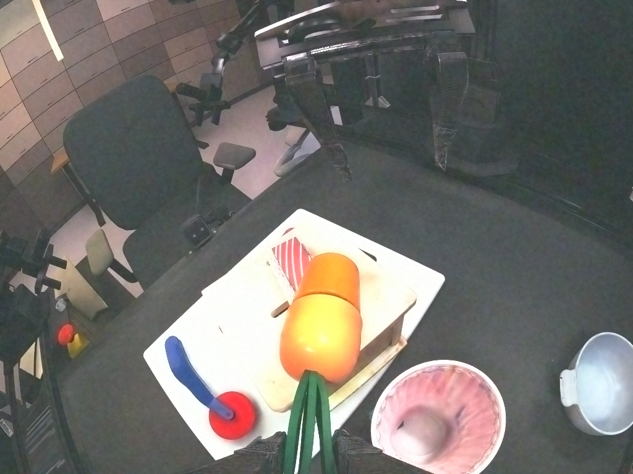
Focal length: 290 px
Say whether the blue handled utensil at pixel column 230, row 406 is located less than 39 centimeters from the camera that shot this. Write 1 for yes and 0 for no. 1
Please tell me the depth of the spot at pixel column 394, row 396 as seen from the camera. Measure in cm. 19.4 centimeters.
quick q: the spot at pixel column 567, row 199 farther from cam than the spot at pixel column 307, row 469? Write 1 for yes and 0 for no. 1
